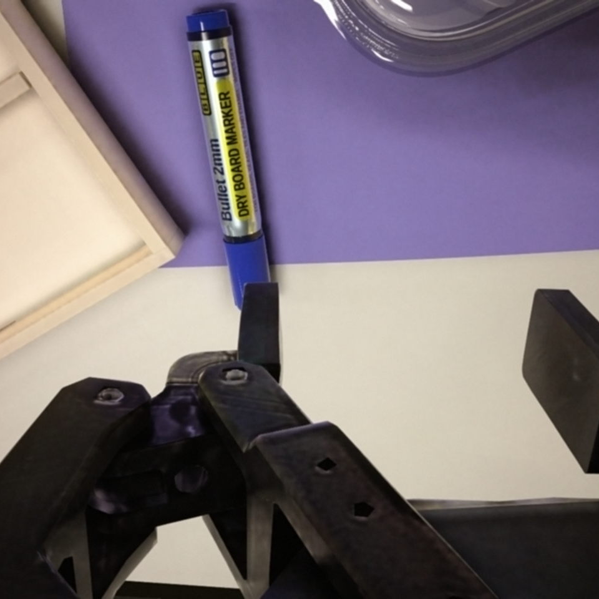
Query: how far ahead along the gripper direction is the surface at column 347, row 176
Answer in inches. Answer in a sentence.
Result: Counting only the direction the gripper points, the surface at column 347, row 176 is ahead of the jaw tips by 7.2 in.
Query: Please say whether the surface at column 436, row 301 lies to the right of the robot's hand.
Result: yes
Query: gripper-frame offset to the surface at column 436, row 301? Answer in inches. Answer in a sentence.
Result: The fingertips will meet the surface at column 436, row 301 after a gripper-frame move of 2.1 in right, 3.2 in down and 7.3 in forward.
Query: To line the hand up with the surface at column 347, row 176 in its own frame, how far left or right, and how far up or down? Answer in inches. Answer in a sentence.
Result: The in-plane displacement from the gripper axis to the surface at column 347, row 176 amounts to 0.3 in right and 0.7 in down.
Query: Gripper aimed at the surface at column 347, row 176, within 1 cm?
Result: no
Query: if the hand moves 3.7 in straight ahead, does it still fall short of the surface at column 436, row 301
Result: yes
